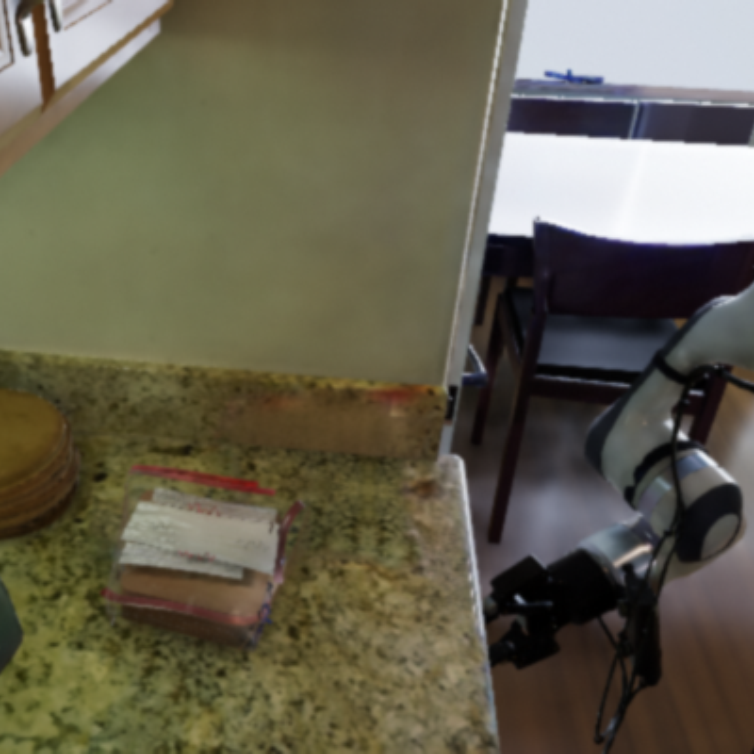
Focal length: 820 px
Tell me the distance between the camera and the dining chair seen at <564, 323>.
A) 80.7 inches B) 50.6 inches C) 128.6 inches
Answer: A) 80.7 inches
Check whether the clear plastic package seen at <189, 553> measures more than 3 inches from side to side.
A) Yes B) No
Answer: A) Yes
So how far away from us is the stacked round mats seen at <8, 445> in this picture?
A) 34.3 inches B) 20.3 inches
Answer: A) 34.3 inches
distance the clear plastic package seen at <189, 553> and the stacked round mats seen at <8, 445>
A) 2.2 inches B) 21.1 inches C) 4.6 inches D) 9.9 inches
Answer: D) 9.9 inches
